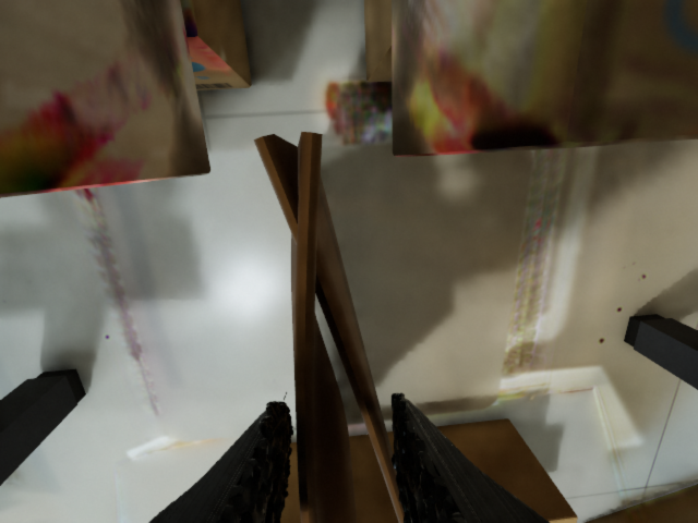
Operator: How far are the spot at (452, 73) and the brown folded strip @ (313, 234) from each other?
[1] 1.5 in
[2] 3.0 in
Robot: [2] 3.0 in
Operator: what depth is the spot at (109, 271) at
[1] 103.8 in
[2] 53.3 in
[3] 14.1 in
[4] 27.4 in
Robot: [3] 14.1 in
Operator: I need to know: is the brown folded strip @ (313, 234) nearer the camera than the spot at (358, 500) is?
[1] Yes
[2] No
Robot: [1] Yes
